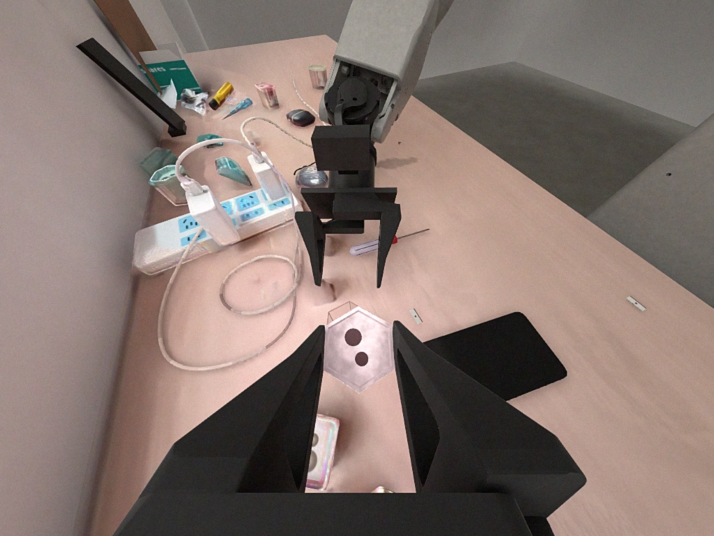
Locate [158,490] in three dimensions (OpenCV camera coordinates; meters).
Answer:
(-0.036, 0.040, 0.037)

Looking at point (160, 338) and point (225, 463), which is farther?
point (160, 338)

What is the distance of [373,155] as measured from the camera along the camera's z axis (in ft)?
0.817

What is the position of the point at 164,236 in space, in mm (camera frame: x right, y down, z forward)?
(-271, -45, 291)

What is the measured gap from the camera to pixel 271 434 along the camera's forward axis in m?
0.050

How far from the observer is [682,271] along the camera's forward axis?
0.924 feet

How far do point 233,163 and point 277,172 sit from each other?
17.7 cm

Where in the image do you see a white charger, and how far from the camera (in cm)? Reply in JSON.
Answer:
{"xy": [200, 201], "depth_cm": 24.2}

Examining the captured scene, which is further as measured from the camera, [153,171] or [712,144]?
[153,171]

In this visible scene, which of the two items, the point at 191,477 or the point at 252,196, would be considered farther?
the point at 252,196

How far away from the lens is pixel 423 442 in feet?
0.268

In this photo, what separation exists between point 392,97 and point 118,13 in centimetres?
75.0

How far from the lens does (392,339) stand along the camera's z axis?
0.117 m

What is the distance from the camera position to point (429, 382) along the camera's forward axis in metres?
0.063

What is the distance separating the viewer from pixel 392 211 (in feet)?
0.691

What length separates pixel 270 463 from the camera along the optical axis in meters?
0.050

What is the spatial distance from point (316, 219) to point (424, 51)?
0.267 meters

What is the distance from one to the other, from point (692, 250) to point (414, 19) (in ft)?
1.476
